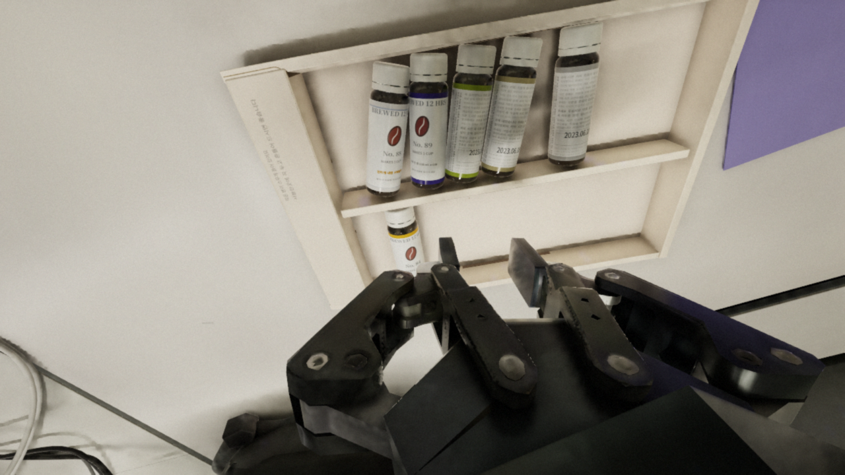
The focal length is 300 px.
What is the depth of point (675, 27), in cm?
18.1
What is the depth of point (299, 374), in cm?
7.2
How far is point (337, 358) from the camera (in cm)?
7.6
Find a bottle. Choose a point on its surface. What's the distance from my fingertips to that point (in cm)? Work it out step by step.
Where the fingertips would meet: pixel (479, 253), depth: about 16.9 cm
Bottle: pixel (470, 128), depth: about 18.1 cm
Ahead = object depth - fingertip depth = 18.1 - 16.9 = 1.2 cm
Right of the fingertips: about -0.3 cm
Down from the fingertips: about -7.5 cm
Straight-line distance = sqrt(ahead^2 + right^2 + down^2) = sqrt(1.2^2 + (-0.3)^2 + (-7.5)^2) = 7.6 cm
